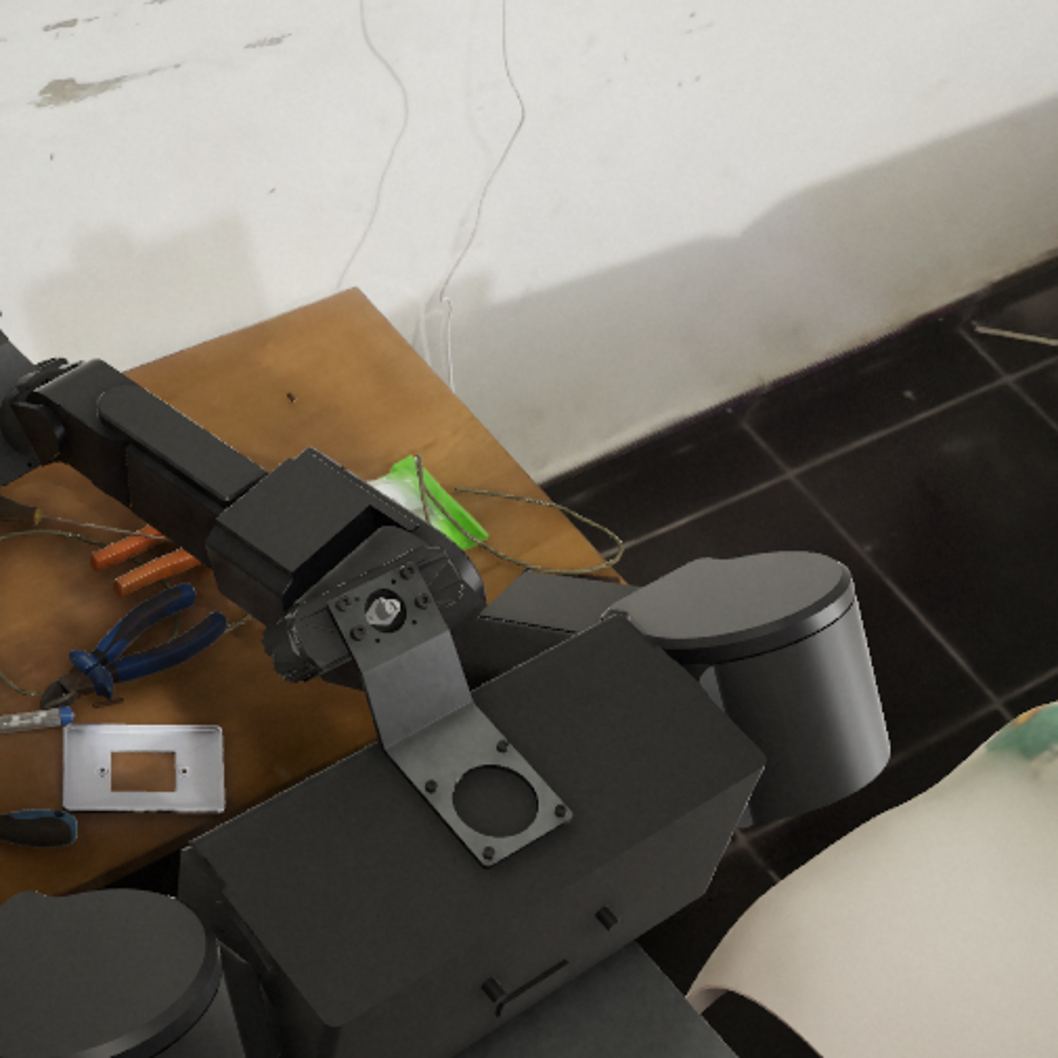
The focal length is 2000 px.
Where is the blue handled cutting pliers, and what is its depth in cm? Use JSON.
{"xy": [101, 665], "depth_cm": 154.0}
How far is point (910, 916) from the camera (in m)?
1.327
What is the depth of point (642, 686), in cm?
96.9
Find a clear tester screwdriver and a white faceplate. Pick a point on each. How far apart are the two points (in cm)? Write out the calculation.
Clear tester screwdriver: pixel (13, 719), depth ~ 149.5 cm
White faceplate: pixel (193, 788), depth ~ 149.8 cm
Gap across the image ~ 14.4 cm
Depth gap = 149.8 - 149.5 = 0.3 cm
Straight-line distance = sqrt(gap across the image**2 + depth gap**2) = sqrt(14.4**2 + 0.3**2) = 14.4 cm
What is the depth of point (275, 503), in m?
1.364
